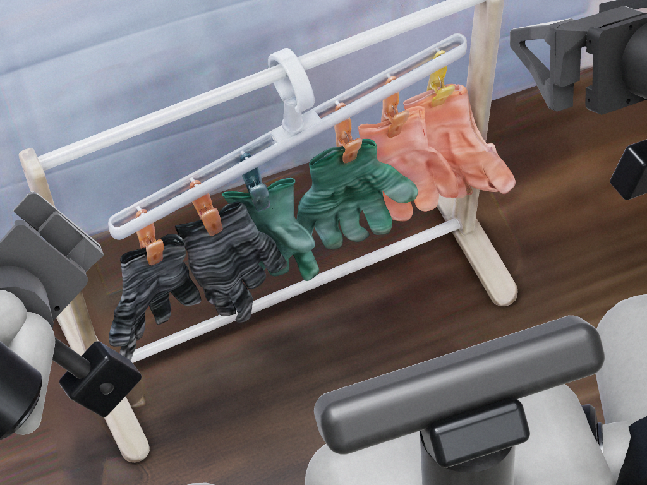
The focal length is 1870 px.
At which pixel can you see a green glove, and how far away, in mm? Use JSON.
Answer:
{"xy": [340, 185], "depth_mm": 1786}

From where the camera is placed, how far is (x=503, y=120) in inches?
83.73

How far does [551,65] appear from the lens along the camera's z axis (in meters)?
1.36

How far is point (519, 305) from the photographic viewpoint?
2.00 m

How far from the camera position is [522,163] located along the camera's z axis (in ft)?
6.87

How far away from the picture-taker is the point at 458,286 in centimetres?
201.4

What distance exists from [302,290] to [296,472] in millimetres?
203

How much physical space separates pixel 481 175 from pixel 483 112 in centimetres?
10.0

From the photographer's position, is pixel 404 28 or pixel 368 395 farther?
pixel 404 28

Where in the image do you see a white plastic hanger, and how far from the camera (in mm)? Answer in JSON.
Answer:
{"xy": [292, 128], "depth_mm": 1670}

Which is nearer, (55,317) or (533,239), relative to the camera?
(55,317)

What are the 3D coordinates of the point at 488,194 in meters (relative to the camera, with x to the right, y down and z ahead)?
(0.184, -0.053, 2.074)

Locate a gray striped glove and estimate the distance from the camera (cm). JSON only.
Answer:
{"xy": [136, 289], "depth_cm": 172.2}

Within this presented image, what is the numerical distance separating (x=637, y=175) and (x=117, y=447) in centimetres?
75.5

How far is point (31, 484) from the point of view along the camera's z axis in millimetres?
1921

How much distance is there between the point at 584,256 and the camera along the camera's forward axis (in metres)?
2.02

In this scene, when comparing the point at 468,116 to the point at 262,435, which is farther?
the point at 262,435

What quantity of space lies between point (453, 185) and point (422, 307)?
19.2 centimetres

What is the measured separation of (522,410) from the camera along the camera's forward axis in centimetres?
112.2

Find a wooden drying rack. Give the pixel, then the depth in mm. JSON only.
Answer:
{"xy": [492, 273], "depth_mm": 2000}

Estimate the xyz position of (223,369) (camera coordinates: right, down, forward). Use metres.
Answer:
(-0.105, 0.135, 1.978)
